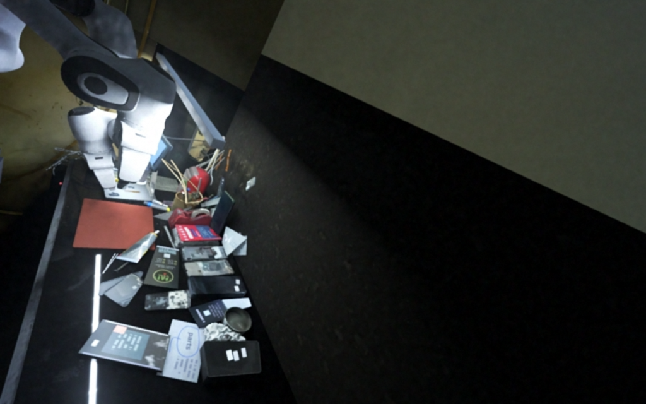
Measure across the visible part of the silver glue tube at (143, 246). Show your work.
Real size ≈ 13.0 cm
Opposite edges: (125, 260), (157, 237)
Apparent size = sqrt((157 - 125)^2 + (260 - 237)^2) = 39 px
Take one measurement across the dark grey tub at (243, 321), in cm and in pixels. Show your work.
Real size ≈ 9.4 cm
Opposite edges: (225, 311), (249, 328)
Apparent size = sqrt((249 - 225)^2 + (328 - 311)^2) = 29 px
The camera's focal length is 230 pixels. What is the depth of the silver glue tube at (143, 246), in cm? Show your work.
Depth = focal length * real size / apparent size = 230 * 13.0 / 39 = 76.7 cm
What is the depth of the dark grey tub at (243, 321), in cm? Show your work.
Depth = focal length * real size / apparent size = 230 * 9.4 / 29 = 74.6 cm
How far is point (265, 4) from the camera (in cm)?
105.8
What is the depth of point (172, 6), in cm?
90.2
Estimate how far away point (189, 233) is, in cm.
94.1
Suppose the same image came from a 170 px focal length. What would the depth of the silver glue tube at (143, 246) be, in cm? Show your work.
Depth = focal length * real size / apparent size = 170 * 13.0 / 39 = 56.7 cm
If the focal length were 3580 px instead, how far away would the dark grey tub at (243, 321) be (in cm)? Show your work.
Depth = focal length * real size / apparent size = 3580 * 9.4 / 29 = 1160.4 cm
